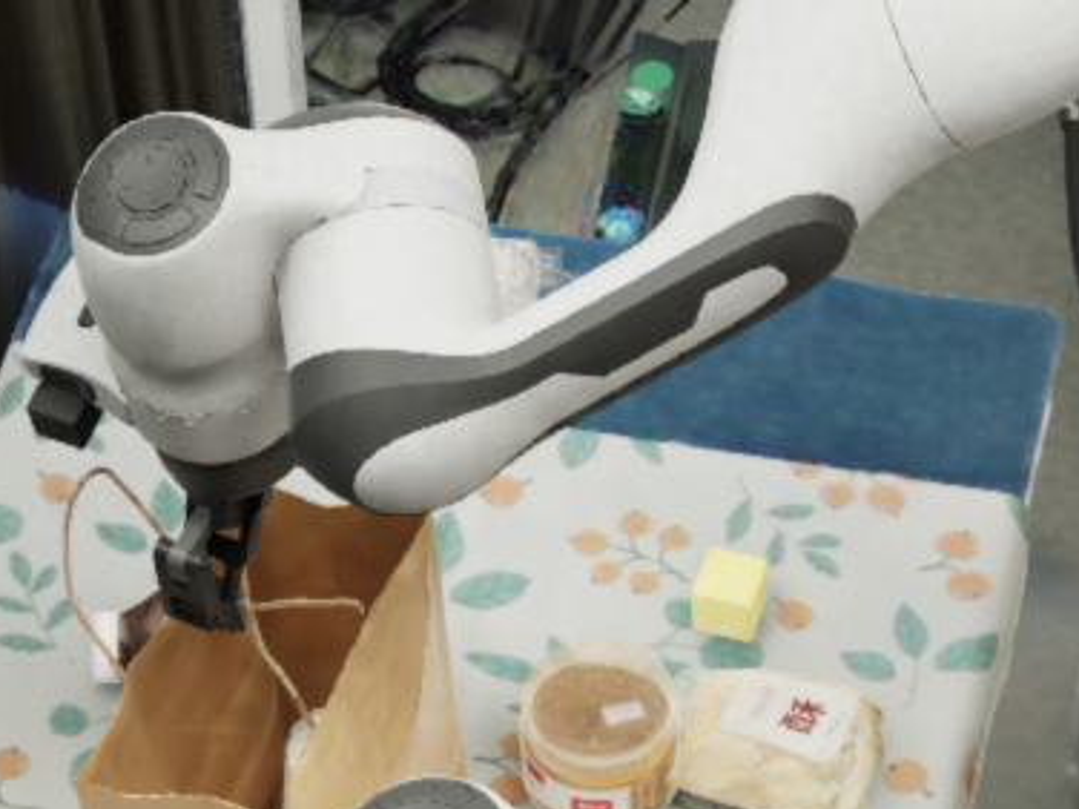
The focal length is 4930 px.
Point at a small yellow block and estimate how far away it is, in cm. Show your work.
Position in the image: (724, 583)
Edge pixels: (719, 633), (739, 554)
Size in pixels = √((739 − 719)² + (633 − 554)²) = 81 px
Actual size ≈ 4.5 cm
Depth = focal length × actual size / size in pixels = 4930 × 4.5 / 81 = 273.9 cm
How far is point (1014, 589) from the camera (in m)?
2.74
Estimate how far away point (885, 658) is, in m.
2.71
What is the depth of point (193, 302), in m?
2.11
